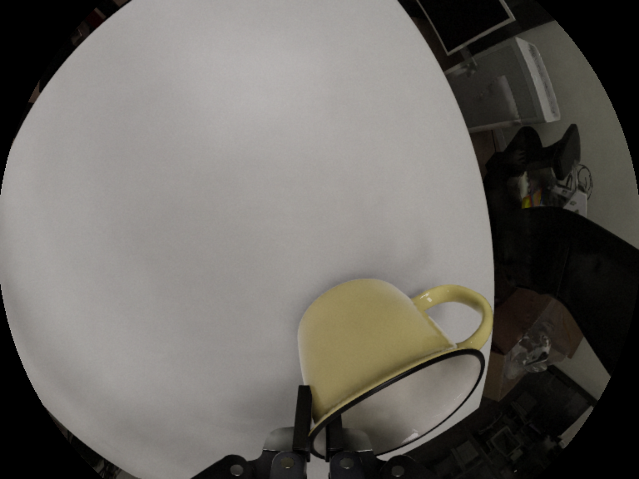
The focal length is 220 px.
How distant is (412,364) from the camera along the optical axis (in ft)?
0.205

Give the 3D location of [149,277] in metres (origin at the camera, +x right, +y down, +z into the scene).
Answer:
(-0.125, 0.028, 0.129)

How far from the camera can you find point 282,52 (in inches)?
4.23

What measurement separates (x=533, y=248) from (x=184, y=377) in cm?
73.8

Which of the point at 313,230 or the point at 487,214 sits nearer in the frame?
the point at 313,230

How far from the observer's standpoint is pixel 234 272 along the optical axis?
0.456ft

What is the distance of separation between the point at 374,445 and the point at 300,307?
0.360ft

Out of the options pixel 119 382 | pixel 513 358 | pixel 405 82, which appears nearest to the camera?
pixel 405 82

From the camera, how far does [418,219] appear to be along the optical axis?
0.152 meters

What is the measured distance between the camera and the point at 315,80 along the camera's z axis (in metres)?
0.116

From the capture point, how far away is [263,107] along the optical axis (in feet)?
0.382

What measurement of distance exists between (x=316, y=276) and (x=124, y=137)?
0.566 ft

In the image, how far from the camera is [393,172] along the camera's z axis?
0.140 metres

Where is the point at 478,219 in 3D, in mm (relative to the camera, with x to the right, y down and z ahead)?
(143, -18, 163)

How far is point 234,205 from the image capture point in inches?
5.07

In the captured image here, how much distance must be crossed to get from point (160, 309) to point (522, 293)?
1.429 metres
